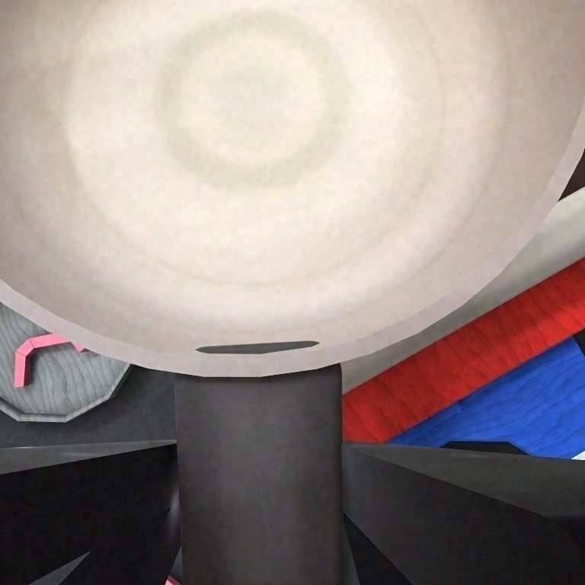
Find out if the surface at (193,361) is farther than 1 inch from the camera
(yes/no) yes
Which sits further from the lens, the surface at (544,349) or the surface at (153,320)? the surface at (544,349)
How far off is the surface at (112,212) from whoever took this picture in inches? approx. 3.9 inches
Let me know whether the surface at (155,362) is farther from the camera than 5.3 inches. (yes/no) no
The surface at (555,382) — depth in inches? approx. 7.1 inches
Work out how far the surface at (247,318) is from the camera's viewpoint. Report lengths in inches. approx. 3.5 inches
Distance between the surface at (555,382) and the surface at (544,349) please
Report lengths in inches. approx. 0.9 inches
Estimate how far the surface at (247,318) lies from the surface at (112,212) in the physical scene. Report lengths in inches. approx. 1.5 inches
